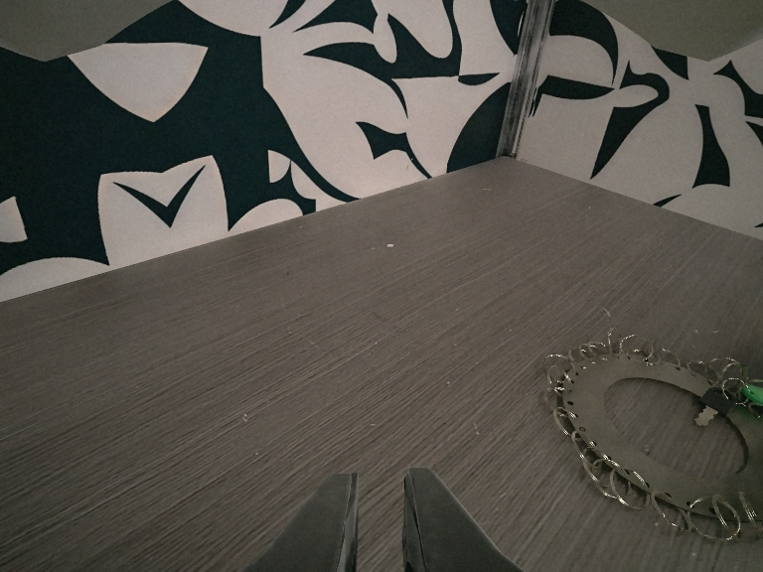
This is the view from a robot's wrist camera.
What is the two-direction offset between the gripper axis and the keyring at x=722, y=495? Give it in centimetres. Right by 19.0 cm, down by 12.9 cm.
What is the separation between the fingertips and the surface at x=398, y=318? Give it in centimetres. 31.7 cm.
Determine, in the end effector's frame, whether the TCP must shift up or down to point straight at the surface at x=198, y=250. Down.
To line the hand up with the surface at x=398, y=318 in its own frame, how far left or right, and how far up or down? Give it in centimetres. Right by 1.4 cm, down by 8.0 cm.
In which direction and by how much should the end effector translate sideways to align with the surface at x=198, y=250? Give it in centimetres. Left by 17.2 cm.
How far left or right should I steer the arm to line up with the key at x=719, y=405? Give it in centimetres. Right by 22.7 cm.
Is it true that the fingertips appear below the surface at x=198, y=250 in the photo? Yes.
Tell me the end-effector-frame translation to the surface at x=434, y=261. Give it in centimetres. Right by 5.2 cm, down by 6.0 cm, forward by 40.7 cm.
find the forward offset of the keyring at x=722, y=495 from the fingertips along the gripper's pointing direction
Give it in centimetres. 15.9 cm.
